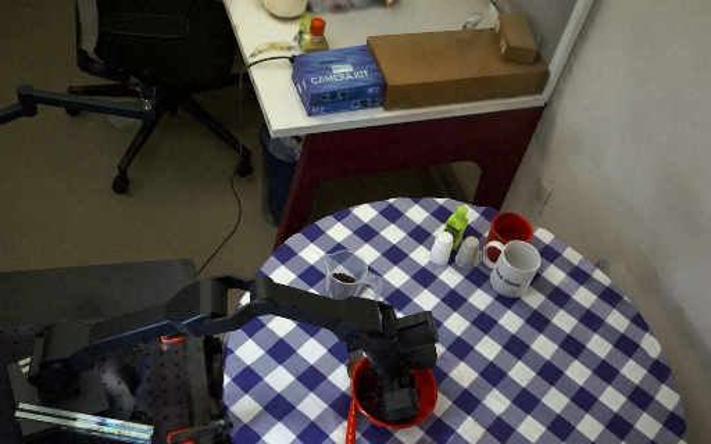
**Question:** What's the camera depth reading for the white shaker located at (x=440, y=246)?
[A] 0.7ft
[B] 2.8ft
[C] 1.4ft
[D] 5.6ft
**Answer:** [D] 5.6ft

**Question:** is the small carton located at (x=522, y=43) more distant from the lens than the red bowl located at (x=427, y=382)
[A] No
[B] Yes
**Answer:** [B] Yes

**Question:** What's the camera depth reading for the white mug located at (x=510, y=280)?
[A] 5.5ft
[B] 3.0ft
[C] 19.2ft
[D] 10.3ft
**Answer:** [A] 5.5ft

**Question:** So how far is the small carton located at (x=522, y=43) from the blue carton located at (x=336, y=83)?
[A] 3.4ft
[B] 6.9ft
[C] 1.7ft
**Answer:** [C] 1.7ft

